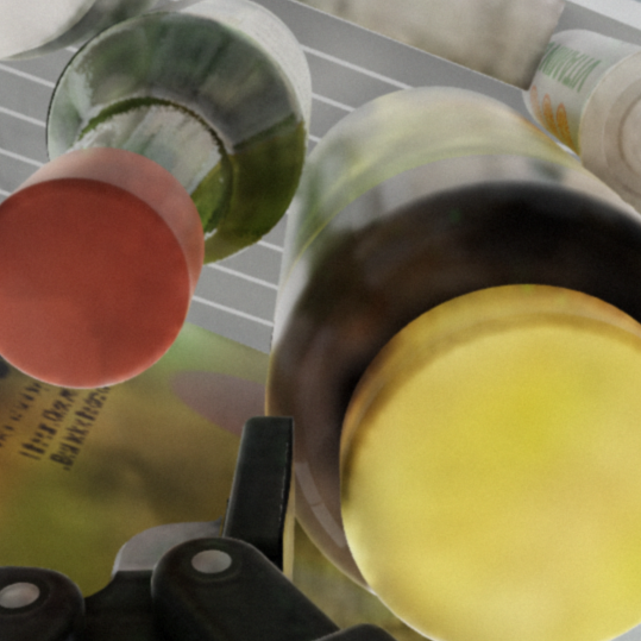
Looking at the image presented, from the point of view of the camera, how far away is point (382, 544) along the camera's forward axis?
6.16 inches

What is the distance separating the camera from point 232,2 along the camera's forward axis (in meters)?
0.254

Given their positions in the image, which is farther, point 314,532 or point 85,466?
point 85,466

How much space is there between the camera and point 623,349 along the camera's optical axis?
0.147 m

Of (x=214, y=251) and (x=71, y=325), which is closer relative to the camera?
(x=71, y=325)

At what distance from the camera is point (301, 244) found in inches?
8.14

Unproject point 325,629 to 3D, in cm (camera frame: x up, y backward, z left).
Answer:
(-2.9, -10.2, 0.0)

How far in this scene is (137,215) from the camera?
0.393 ft

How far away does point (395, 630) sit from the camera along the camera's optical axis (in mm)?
209

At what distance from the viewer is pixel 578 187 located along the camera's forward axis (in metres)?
0.173

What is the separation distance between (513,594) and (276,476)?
0.045 m

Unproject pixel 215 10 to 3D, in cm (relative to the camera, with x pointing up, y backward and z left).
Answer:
(6.3, -22.1, 2.1)

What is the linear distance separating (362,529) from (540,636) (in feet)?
0.105

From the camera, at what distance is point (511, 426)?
0.494 ft

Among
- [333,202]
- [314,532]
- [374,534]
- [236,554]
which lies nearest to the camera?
[236,554]

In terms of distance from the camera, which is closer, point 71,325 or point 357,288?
point 71,325

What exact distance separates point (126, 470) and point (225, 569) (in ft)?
0.374

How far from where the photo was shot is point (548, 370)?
148mm

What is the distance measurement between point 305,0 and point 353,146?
5.0cm

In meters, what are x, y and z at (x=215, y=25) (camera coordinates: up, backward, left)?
(0.054, -0.199, 0.019)

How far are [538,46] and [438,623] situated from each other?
163 millimetres

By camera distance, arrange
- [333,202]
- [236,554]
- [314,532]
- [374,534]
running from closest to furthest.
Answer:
[236,554], [374,534], [314,532], [333,202]

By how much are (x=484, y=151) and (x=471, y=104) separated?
0.066 meters
